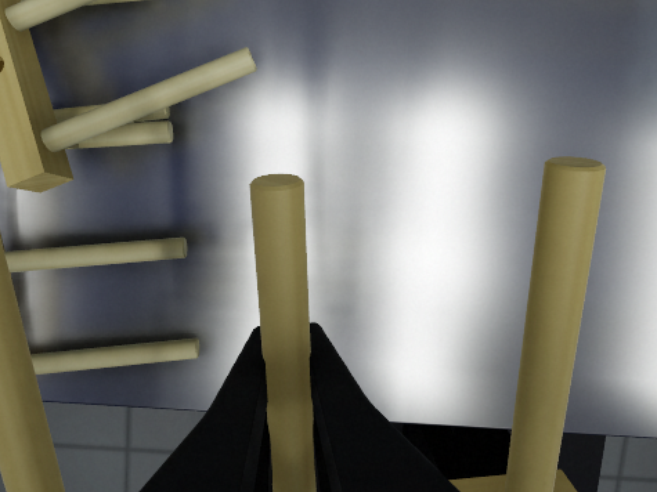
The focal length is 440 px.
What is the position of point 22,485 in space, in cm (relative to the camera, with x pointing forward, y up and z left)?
(8.8, -4.5, 5.9)

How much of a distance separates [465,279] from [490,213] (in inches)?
1.37

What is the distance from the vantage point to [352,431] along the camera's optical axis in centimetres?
6.6

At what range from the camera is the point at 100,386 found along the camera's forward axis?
22.7 centimetres

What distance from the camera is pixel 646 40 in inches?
8.15

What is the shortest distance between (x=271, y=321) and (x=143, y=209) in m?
0.152

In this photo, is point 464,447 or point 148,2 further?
point 464,447

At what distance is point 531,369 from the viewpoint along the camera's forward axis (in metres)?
0.096

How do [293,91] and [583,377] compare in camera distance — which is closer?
[293,91]

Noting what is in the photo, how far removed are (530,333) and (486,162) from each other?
13.8 cm

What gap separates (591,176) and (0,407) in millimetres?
111

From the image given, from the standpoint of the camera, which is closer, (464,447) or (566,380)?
(566,380)

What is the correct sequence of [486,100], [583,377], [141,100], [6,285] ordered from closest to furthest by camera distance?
[6,285] → [141,100] → [486,100] → [583,377]

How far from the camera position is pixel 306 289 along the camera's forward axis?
8.2 cm

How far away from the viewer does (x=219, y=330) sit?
225 mm

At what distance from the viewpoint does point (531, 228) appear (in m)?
0.225

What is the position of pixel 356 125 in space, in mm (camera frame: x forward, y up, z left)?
(205, 58, -13)

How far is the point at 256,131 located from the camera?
202 millimetres

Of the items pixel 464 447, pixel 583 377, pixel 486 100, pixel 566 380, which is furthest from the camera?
pixel 464 447

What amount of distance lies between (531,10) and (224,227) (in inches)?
6.92

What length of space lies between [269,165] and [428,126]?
0.078 metres

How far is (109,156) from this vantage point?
19.9cm

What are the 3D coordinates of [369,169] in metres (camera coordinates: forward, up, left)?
(0.211, 0.038, -0.019)
